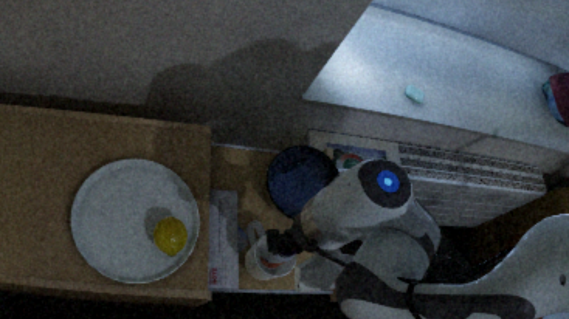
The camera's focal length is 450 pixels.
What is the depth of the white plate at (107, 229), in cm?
92.8
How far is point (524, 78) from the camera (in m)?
1.429
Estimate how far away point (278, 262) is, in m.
0.850
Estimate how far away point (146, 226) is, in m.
0.901
